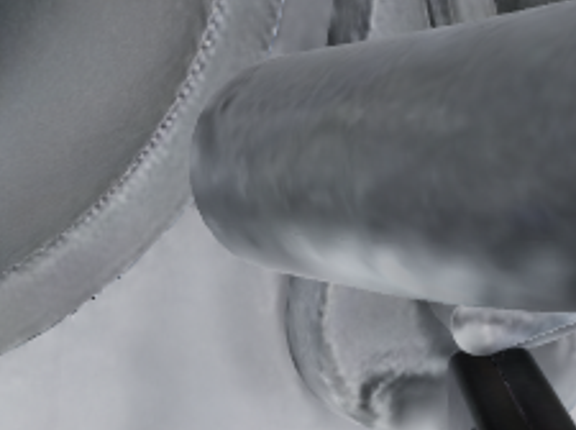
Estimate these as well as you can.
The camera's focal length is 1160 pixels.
Pixel [226, 428] lies at roughly 20 centimeters from the camera.
With pixel [290, 218] set to zero depth, pixel [428, 16] sits at 11 centimeters.
Relative to the camera, pixel [375, 21] sits at a depth of 19 centimeters.
Looking through the camera, pixel [116, 67] is about 21 centimeters away.
